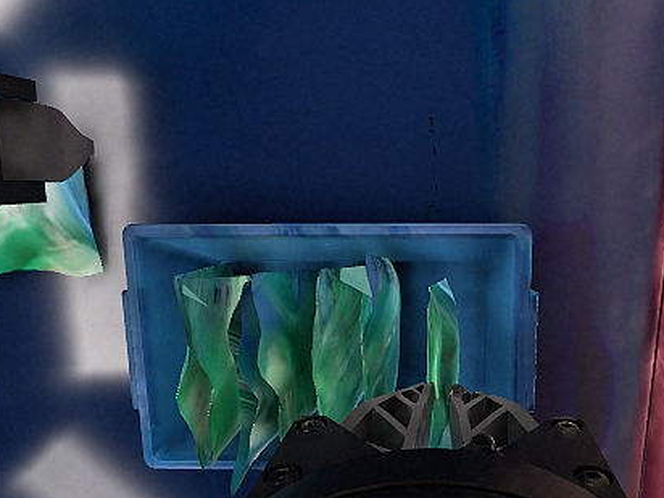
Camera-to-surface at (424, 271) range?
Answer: 0.232 metres
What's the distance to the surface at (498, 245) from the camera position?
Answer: 0.193 metres
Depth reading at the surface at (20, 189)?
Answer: 0.177 metres
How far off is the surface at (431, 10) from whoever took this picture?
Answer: 0.219 metres
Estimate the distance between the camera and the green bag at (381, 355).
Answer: 0.193 metres
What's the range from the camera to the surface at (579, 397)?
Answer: 0.227 metres
